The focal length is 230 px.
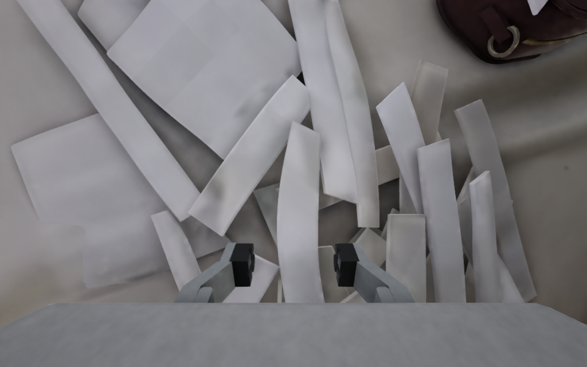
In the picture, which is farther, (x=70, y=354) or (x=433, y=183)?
(x=433, y=183)

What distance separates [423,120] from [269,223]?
15.8cm

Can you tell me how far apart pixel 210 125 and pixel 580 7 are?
29.0cm

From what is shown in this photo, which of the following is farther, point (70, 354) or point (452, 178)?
point (452, 178)

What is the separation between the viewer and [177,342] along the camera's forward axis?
0.07m

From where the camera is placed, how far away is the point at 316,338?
71 millimetres

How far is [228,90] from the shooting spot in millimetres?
191

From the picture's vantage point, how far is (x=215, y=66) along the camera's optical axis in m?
0.19

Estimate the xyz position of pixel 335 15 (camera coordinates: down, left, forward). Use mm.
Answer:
(-153, -38, 205)

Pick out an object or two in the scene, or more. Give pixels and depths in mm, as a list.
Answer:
- white strip (305, 217): 160 mm

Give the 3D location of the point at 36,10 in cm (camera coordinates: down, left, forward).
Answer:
(-13.7, 20.3, 17.8)

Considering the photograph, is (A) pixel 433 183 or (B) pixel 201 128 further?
(B) pixel 201 128

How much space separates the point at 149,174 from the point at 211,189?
2.00 inches

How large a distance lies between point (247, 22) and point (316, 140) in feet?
0.40

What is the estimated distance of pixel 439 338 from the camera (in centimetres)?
7.1

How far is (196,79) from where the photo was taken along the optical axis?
0.619 ft

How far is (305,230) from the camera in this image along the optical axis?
159 millimetres

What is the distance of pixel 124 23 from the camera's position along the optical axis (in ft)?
0.65
